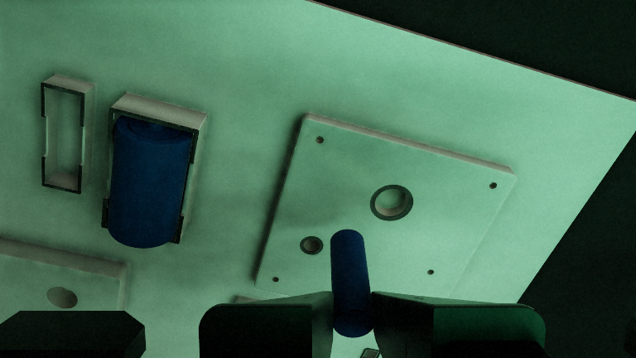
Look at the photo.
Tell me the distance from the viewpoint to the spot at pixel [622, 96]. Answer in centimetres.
Looks like 22.0 cm.
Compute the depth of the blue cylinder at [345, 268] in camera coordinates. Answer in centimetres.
Looks like 19.2 cm.
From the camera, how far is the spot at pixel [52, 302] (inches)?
I'd estimate 10.4 in.
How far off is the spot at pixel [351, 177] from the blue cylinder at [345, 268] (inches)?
They're about 2.1 in apart.
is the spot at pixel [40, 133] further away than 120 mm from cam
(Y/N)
Y
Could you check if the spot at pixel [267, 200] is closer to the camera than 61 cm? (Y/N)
Y
